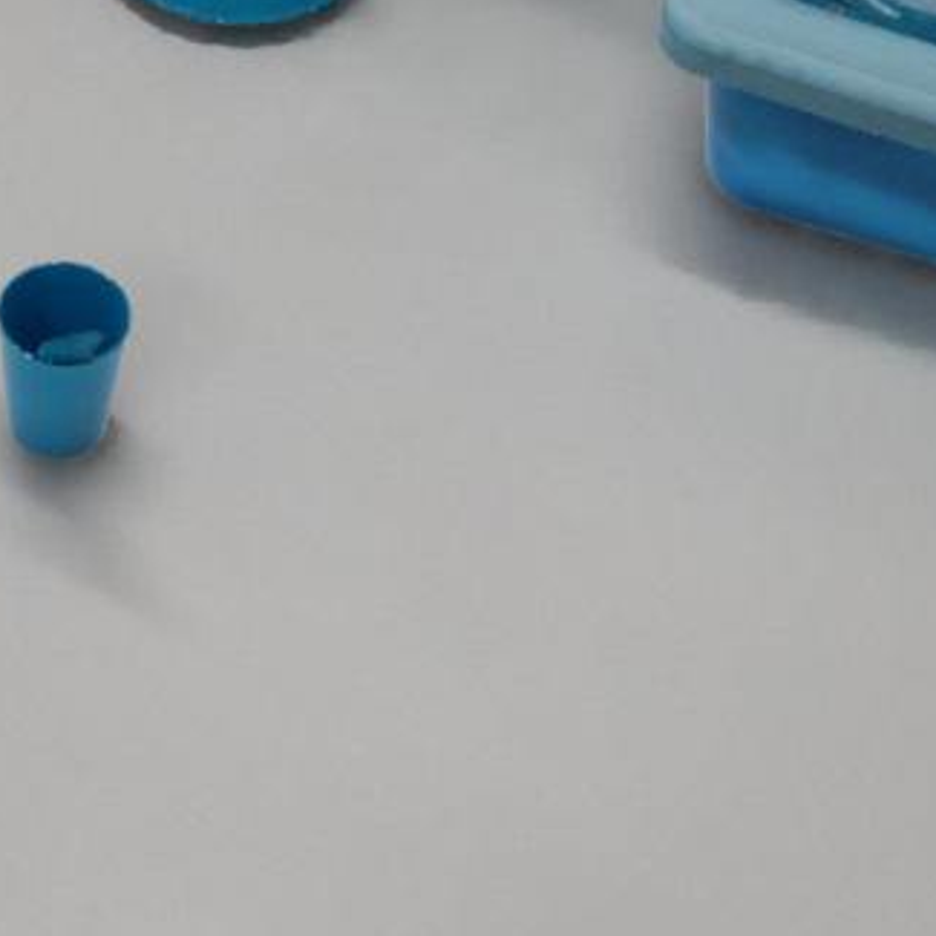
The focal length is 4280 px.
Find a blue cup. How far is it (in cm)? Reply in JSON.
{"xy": [38, 416], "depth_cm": 131.8}
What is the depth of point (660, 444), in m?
1.362
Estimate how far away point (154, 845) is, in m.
1.258
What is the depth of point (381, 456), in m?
1.350
